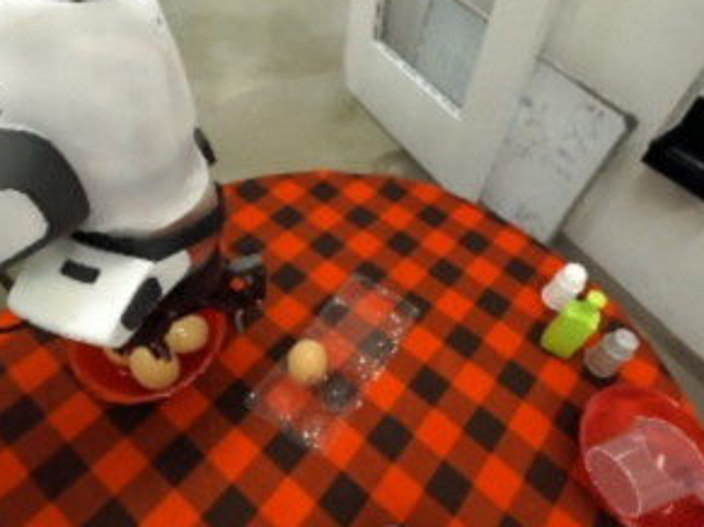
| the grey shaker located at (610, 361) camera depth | 0.569 m |
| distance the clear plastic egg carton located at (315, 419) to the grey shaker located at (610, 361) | 0.373 m |
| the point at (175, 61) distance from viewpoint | 0.218 m |
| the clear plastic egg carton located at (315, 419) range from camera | 0.537 m |
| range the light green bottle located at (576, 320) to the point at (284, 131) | 1.660 m |
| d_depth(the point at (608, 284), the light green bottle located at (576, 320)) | 0.984 m |
